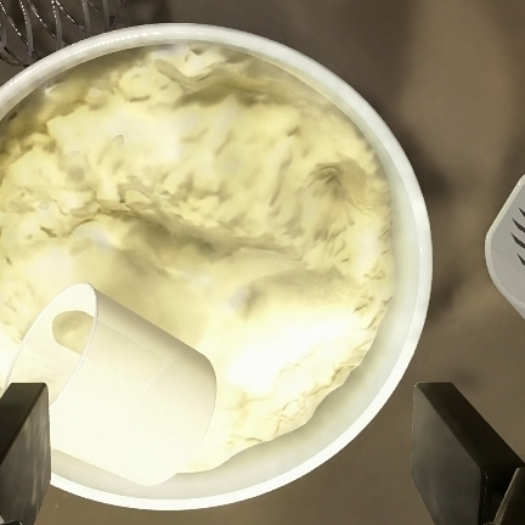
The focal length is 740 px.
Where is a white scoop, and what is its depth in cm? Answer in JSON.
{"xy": [142, 412], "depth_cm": 20.4}
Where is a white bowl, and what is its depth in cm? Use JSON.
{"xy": [356, 390], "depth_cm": 25.9}
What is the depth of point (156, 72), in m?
0.224
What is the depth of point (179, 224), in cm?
23.5
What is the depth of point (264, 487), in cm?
25.8
